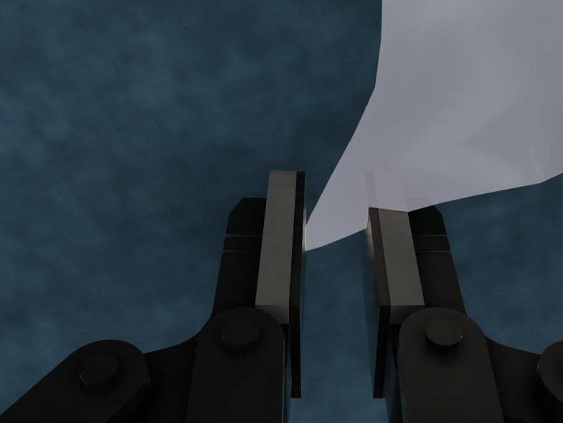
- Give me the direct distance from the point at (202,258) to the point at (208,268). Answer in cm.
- 0.4 centimeters
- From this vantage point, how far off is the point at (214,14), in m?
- 0.152 meters
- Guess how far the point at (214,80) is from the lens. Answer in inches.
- 6.3 inches
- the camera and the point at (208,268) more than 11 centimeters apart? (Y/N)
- Y
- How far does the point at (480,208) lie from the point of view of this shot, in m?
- 0.175 meters
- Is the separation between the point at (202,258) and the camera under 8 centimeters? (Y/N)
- N
